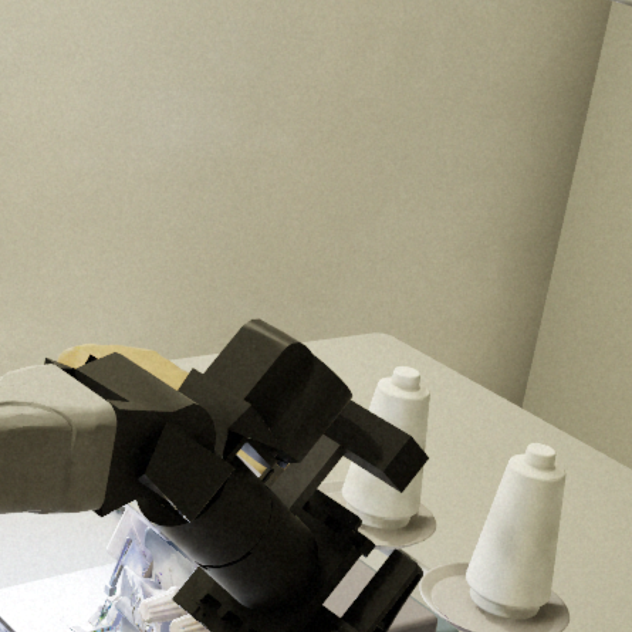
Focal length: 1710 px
| line length the spot at pixel column 590, row 554 to the spot at pixel column 621, row 520 (centimetres) | 10.4 |
| more distant of the spot at pixel column 590, row 554 / the spot at pixel column 367, row 446 | spot at pixel column 590, row 554 |
| the spot at pixel column 621, row 520 camera distance (centimetres) | 183.9 |
| distance the spot at pixel column 293, row 360 to the spot at pixel column 504, row 581 (centimetres) | 50.5 |
| more remote of the spot at pixel column 232, row 364 and the spot at pixel column 504, row 581 | spot at pixel column 504, row 581 |
| range the spot at pixel column 203, row 591 to the spot at pixel column 367, row 446 (centimetres) | 13.1 |
| measured depth of the spot at pixel column 203, row 591 (centimetres) | 97.5 |
